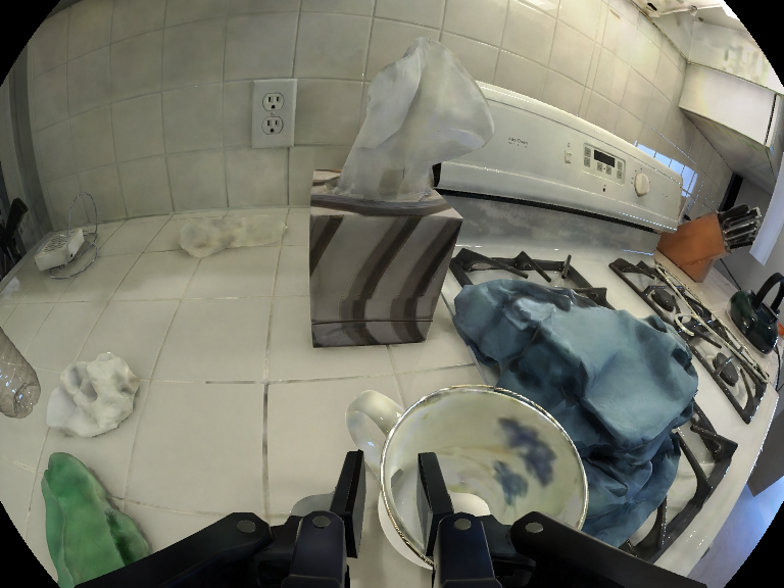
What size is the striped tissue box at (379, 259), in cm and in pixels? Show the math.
Real span: about 10.8 cm
Edges: (308, 258), (450, 261)
Apparent span = sqrt((450 - 308)^2 + (261 - 258)^2) = 142 px
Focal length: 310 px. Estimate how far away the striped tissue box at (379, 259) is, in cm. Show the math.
Distance = focal length * real span / apparent span = 310 * 10.8 / 142 = 23.6 cm
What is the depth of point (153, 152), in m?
0.366
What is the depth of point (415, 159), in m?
0.225
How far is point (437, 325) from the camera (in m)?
0.316
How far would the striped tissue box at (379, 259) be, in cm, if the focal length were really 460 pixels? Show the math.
Distance = focal length * real span / apparent span = 460 * 10.8 / 142 = 35.0 cm
